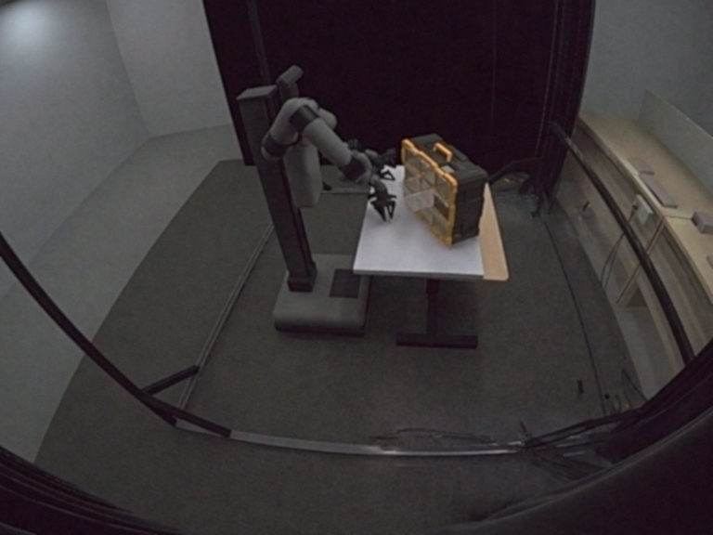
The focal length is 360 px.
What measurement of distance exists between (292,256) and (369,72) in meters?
1.727

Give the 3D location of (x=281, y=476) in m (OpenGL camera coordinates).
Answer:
(-0.326, -0.912, -1.344)

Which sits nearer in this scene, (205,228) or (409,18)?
(409,18)

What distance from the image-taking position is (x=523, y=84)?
2.306 meters

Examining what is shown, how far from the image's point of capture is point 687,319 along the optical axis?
1111 millimetres

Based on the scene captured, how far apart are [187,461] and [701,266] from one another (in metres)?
2.529

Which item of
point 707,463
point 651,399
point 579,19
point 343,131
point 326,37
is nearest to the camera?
point 707,463

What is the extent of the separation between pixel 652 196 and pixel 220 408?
98.55 inches

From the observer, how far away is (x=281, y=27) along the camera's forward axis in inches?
91.27

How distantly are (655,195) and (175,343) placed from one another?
2826 mm

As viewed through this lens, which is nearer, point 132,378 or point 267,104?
point 267,104

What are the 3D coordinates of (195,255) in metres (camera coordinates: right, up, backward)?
(-1.190, 0.086, -2.446)

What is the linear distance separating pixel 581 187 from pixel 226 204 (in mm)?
2875

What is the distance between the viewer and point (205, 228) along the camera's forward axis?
267.0 cm

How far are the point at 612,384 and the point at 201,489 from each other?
2065 mm

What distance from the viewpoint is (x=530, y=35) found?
6.650 ft

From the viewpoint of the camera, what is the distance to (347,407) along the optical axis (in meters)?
1.567

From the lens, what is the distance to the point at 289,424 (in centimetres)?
152.6

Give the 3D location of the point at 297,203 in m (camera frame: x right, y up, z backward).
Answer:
(-0.240, 0.259, -1.419)

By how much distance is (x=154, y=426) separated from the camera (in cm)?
152.1

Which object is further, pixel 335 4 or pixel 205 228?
pixel 205 228

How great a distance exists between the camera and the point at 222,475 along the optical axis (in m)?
1.350

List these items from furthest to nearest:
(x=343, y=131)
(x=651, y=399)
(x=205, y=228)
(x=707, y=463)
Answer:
(x=343, y=131) > (x=205, y=228) > (x=651, y=399) > (x=707, y=463)
